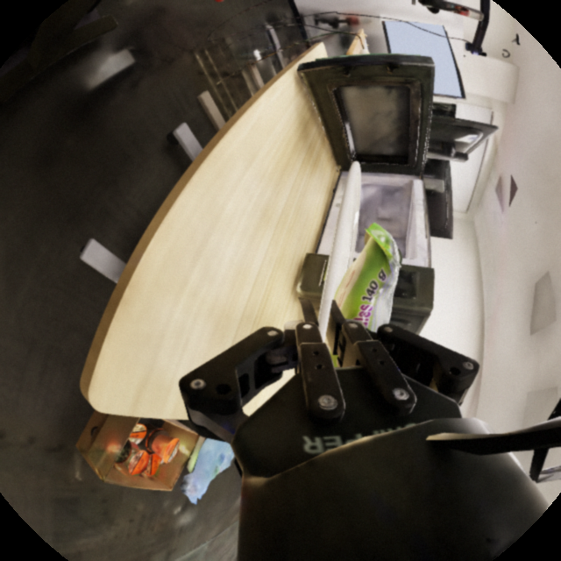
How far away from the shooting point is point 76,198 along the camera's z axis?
0.540m

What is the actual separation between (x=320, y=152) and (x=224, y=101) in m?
0.954

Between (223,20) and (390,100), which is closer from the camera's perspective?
(390,100)

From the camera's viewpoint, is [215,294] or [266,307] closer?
[215,294]

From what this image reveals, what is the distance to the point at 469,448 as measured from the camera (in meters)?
0.022

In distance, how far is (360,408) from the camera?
0.070 meters

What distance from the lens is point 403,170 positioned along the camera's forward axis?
54.6cm

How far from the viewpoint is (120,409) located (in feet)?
0.485

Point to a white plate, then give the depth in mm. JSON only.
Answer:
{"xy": [348, 202], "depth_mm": 143}

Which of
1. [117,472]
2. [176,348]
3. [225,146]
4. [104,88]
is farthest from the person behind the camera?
[117,472]

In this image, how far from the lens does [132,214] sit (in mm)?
757

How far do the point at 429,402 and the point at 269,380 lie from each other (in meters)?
0.076

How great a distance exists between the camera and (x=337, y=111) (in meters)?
0.414

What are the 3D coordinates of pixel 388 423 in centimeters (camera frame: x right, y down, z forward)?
(3.4, 4.5, 6.2)

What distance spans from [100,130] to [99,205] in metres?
0.267

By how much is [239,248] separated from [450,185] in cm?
133.8

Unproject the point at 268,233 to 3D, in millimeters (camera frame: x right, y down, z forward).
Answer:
(-17, -67, 343)

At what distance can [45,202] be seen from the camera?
1.452 feet
